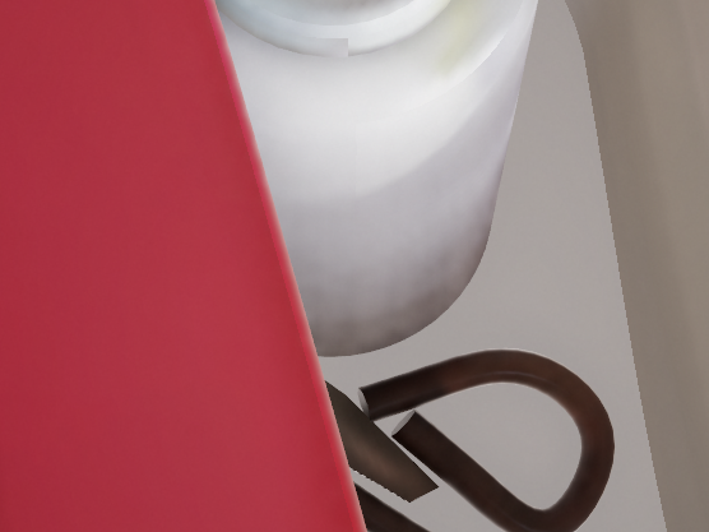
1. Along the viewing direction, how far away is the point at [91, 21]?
It's 4.3 inches away.
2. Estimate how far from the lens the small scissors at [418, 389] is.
Around 10.1 inches.
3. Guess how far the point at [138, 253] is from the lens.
4.2 inches, roughly.
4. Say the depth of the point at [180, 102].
Looks like 4.3 inches.
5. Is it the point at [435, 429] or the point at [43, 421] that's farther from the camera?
The point at [435, 429], by depth.
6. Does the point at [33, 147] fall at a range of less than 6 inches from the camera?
yes
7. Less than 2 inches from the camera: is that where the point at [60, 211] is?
no
